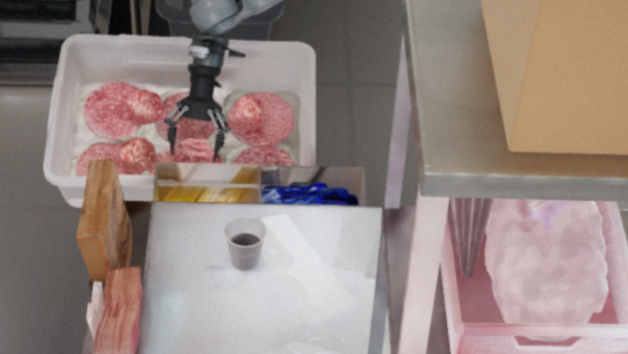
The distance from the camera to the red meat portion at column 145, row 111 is 2.58 metres.
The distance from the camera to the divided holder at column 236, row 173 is 2.42 metres.
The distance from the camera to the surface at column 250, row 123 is 2.59 metres.
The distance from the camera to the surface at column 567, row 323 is 1.50 metres.
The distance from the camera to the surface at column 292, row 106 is 2.67 metres.
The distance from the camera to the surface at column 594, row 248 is 1.58 metres.
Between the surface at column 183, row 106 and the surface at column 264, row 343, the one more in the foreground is the surface at column 264, row 343.
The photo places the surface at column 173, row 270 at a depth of 2.19 metres.
